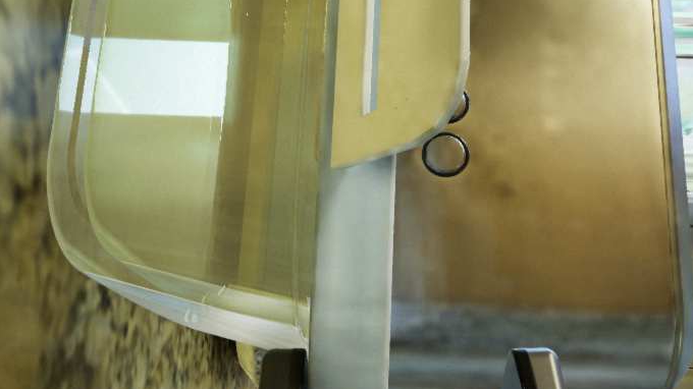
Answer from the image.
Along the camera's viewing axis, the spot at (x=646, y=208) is 11.9 in out.
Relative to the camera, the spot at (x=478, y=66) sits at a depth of 12.7 in.
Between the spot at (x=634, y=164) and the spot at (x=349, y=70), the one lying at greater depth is the spot at (x=634, y=164).
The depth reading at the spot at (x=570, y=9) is 13.0 in.
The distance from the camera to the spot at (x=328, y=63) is 4.6 in.
